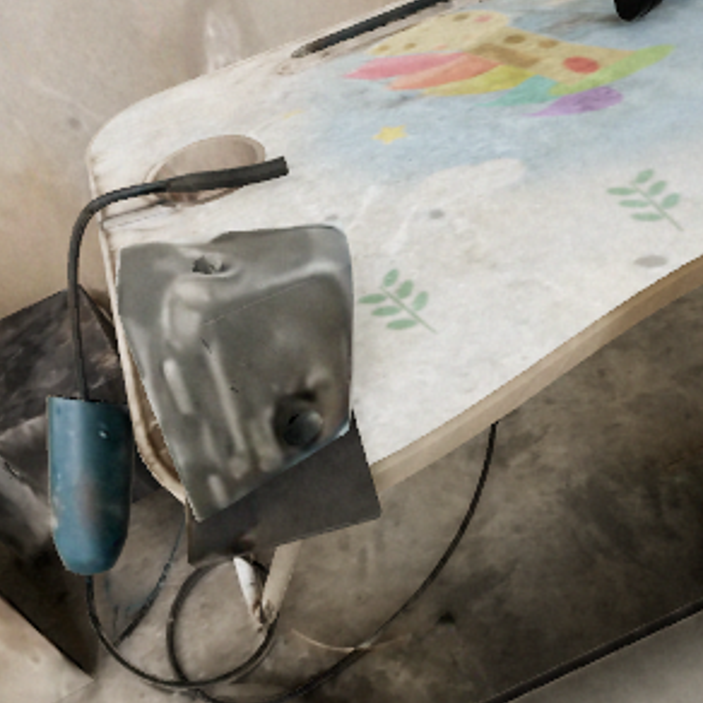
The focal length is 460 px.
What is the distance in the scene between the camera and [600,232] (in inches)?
8.90

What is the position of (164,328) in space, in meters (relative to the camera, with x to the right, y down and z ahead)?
(-0.047, 0.001, 0.125)

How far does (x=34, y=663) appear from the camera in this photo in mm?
302

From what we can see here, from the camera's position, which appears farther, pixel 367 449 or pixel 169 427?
pixel 367 449

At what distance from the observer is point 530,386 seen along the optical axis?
0.578 feet

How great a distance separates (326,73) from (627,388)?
367mm

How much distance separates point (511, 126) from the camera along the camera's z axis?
30.6 centimetres

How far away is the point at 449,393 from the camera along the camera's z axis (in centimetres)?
17.4

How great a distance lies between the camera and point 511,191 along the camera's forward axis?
10.28 inches

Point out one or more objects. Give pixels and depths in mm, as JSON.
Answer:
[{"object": "blue grinder housing", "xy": [97, 458], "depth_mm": 309}, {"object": "grey faceted block", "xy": [258, 299], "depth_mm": 126}]

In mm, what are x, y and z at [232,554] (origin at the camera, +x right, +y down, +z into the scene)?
(-39, 71, 136)

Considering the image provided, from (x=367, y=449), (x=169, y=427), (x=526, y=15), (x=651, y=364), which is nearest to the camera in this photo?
(x=169, y=427)

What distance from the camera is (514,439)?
0.43 metres

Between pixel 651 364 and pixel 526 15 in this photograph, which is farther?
pixel 651 364

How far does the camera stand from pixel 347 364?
0.15 metres

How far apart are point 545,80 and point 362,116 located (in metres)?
0.11

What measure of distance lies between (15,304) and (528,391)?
501mm

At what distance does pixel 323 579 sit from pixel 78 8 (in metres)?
0.45
